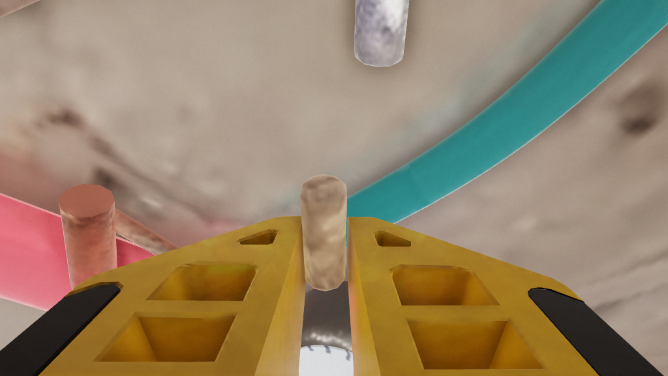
**Question:** Is the teal hose seen at <604, 55> left or right of the robot hand?
A. right B. left
**Answer:** A

**Question:** how far forward must the claw go to be level with the teal hose seen at <604, 55>
A. 9.5 cm B. 18.7 cm C. 4.8 cm
**Answer:** C

